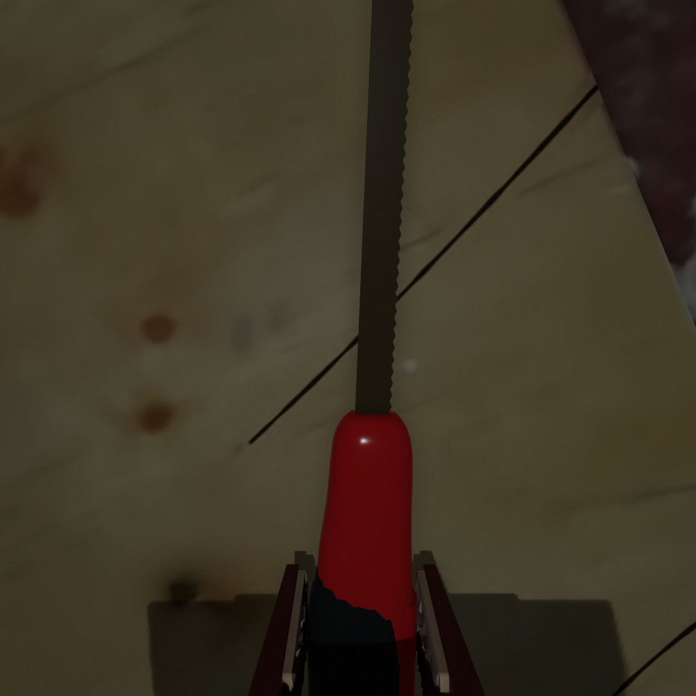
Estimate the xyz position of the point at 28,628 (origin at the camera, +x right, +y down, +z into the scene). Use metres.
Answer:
(-0.103, 0.090, 0.171)

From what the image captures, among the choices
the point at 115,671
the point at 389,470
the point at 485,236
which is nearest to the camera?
the point at 389,470

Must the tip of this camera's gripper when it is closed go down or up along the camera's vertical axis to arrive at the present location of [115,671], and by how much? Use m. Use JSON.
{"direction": "down", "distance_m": 0.032}

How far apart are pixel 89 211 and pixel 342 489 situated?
0.334 feet

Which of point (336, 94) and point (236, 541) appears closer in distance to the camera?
point (336, 94)

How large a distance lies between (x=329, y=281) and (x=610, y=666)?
156mm

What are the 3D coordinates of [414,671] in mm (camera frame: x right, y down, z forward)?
(18, 88, 144)

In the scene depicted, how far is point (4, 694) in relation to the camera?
175mm

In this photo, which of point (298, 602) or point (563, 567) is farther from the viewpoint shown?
point (563, 567)

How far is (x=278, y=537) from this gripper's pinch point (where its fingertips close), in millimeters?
32

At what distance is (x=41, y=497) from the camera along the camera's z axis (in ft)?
0.533

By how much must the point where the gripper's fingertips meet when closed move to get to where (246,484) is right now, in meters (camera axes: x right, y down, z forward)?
(-0.035, -0.032, 0.009)

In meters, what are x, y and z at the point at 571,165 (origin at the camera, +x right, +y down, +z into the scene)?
(0.061, -0.050, 0.146)

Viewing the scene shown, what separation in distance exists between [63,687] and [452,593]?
13.1 centimetres

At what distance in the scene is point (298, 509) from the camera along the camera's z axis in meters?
0.164

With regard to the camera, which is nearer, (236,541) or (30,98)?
(30,98)

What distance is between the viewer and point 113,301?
15.1 centimetres

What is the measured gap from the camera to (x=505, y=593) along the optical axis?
0.556 feet

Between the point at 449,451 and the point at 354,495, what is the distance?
0.141 feet

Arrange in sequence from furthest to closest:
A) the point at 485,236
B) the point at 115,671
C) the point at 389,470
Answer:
the point at 115,671
the point at 485,236
the point at 389,470

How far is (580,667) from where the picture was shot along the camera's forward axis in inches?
6.88

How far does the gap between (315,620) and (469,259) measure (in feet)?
0.346

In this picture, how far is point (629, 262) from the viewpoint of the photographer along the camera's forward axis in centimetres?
15.0

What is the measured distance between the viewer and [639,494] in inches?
6.44

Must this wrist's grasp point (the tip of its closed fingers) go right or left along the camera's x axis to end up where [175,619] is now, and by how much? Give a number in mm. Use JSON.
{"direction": "left", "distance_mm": 59}

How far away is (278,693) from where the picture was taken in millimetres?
107
